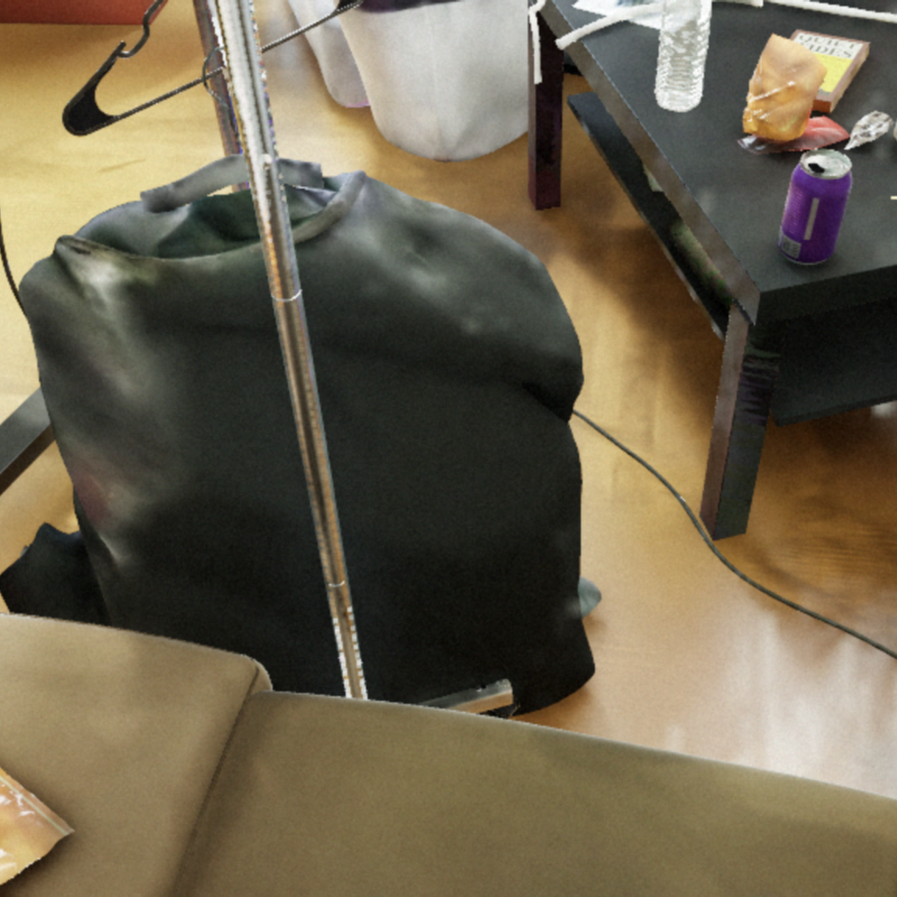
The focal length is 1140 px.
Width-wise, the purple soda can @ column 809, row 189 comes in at 0.06 m.
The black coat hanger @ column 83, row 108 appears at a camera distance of 1.23 m.
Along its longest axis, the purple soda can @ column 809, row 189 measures 0.13 m.
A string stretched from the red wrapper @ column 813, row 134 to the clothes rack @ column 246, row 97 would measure 0.98 m.
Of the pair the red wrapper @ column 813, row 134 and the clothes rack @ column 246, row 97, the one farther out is the red wrapper.
